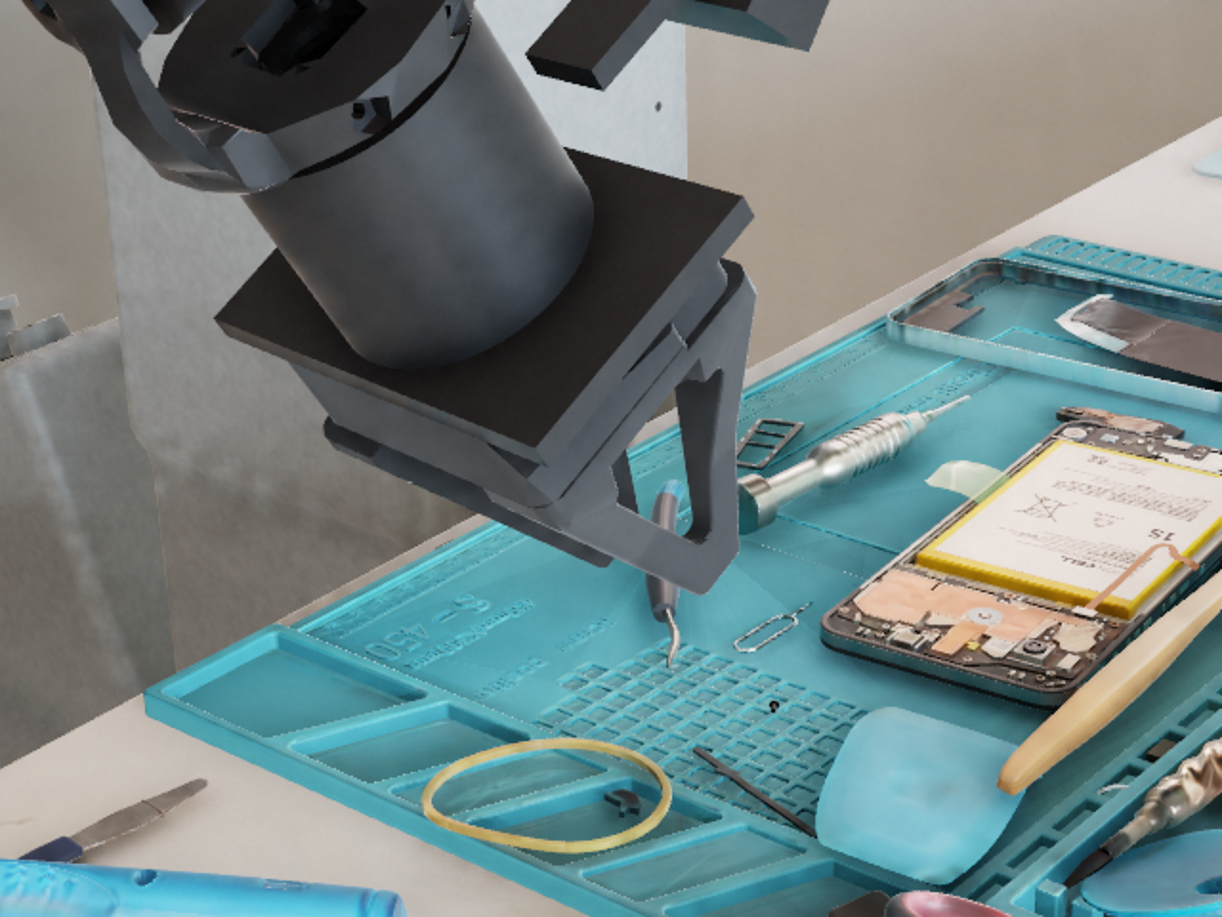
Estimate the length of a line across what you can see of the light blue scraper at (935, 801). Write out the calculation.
Actual size ≈ 4.7 cm
Endpoints: (832, 767), (1006, 825)
Size in pixels = sqrt((1006 - 832)^2 + (825 - 767)^2) = 183 px
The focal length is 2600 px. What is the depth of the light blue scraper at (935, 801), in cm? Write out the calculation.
Depth = focal length * actual size / size in pixels = 2600 * 4.7 / 183 = 66.8 cm
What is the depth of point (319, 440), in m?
0.98
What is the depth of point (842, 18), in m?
2.12
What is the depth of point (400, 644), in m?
0.72
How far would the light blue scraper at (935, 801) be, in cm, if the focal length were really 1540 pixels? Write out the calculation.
Depth = focal length * actual size / size in pixels = 1540 * 4.7 / 183 = 39.6 cm
